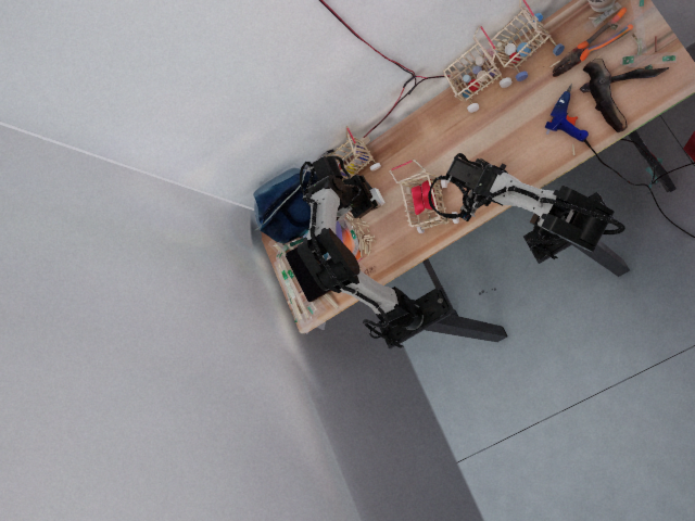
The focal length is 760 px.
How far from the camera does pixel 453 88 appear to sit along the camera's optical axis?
1993mm

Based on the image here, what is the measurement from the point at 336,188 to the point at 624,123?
715 millimetres

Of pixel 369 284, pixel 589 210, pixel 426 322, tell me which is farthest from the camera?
pixel 426 322

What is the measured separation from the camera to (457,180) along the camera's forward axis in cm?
175.6

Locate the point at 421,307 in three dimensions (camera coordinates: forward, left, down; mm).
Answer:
(2029, -198, 126)

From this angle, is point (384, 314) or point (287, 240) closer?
point (384, 314)

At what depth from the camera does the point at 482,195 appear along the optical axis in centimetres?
167.1

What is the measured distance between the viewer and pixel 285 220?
2.19 meters

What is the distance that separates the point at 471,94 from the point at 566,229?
65.0cm

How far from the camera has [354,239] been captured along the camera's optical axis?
2168 mm

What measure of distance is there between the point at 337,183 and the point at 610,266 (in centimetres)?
96.9

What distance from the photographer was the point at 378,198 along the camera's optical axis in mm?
2108

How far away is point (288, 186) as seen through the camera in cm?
211.9

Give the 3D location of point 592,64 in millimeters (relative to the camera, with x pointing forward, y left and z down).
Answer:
(1900, -609, -488)

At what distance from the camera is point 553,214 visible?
151.5cm

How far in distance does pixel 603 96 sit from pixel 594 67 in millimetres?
79

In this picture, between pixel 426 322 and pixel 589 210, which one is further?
pixel 426 322
